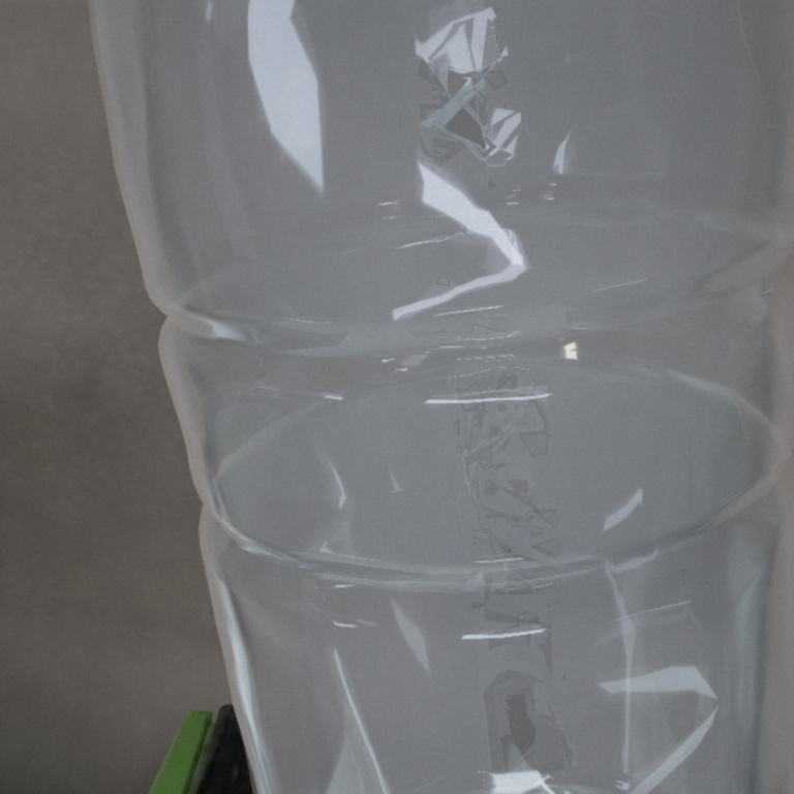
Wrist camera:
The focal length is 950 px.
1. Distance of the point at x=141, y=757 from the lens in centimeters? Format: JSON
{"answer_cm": 19.8}
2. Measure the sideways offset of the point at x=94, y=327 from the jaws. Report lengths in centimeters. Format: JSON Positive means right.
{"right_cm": -7.6}
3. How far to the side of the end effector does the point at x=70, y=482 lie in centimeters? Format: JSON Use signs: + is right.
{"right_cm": -8.4}
